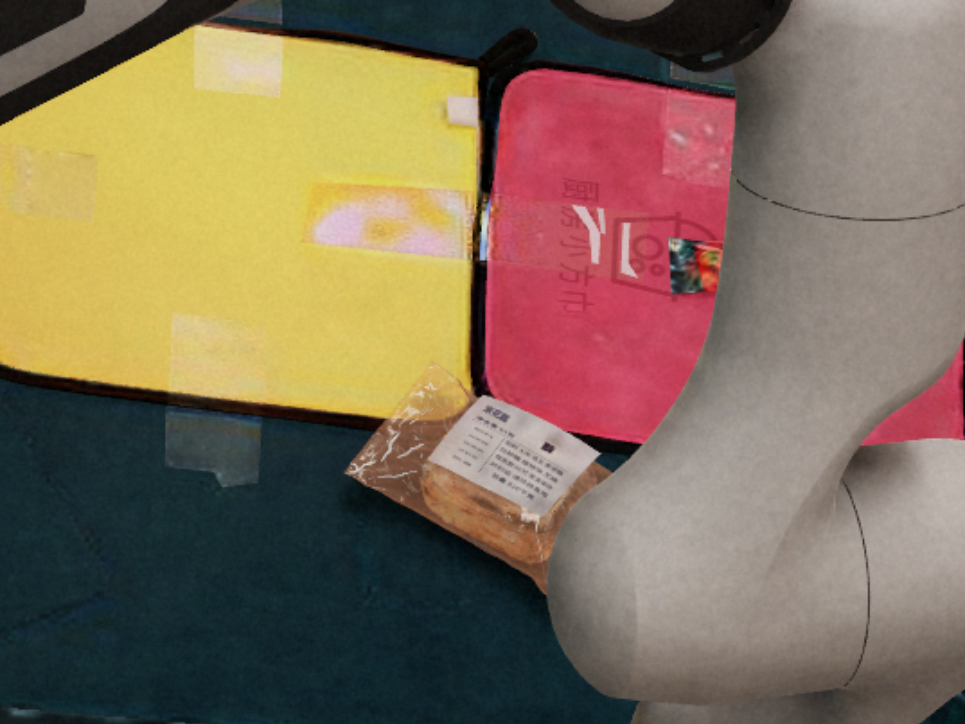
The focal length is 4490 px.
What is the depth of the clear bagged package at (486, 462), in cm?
253.4
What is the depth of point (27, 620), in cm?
237.6
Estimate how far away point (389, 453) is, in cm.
246.4
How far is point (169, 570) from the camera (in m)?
2.414
